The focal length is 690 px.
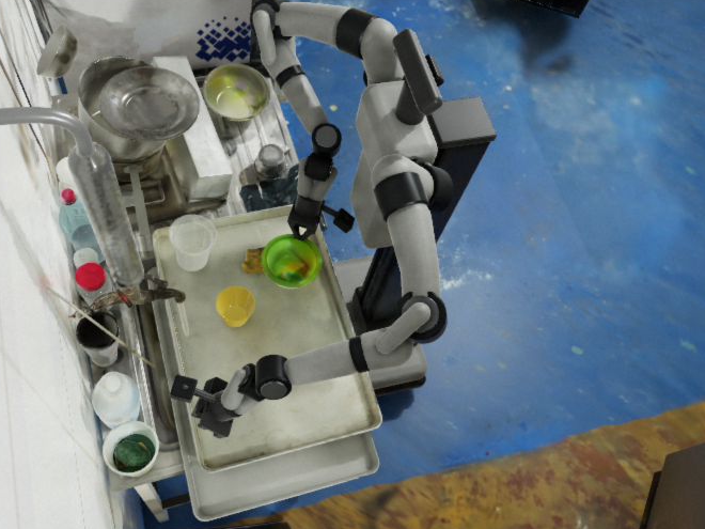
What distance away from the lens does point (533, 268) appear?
277.0 centimetres

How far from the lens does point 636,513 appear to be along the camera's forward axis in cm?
236.5

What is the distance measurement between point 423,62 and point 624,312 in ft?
6.048

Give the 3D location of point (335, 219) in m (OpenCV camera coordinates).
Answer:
(-0.037, -0.100, 1.536)

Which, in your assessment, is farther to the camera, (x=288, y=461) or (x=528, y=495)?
(x=528, y=495)

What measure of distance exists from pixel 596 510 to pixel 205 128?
1.788m

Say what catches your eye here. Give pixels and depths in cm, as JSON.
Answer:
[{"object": "green bowl", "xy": [290, 265], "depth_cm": 164.1}, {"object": "yellow cup", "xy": [236, 292], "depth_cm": 159.2}, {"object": "clear plastic cup", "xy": [182, 235], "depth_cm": 163.6}]

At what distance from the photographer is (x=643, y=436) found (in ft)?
8.210

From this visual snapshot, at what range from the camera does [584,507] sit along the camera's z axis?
2348 millimetres

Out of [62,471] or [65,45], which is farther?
[65,45]

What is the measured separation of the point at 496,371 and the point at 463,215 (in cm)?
66.9

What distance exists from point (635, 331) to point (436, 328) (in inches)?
71.50

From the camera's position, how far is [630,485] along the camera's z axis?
2.409 meters

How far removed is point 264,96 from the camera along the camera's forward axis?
1.922 m

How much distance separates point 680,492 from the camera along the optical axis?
84.29 inches

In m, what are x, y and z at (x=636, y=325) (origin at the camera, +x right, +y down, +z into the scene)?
(1.105, 0.238, 2.717)

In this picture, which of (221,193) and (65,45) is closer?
(65,45)

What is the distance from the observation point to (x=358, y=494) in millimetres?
2254
